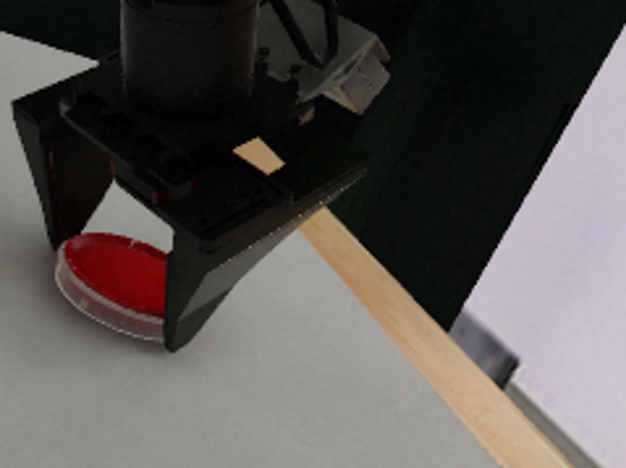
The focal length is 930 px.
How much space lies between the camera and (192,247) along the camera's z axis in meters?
0.368

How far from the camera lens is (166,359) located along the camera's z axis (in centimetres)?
42.0

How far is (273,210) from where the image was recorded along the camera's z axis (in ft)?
1.254

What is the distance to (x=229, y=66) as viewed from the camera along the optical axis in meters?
0.380

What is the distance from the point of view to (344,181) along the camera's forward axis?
0.416 m

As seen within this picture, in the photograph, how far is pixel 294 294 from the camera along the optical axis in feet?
1.841

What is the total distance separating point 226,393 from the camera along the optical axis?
1.370 feet

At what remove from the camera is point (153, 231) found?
55.2 centimetres
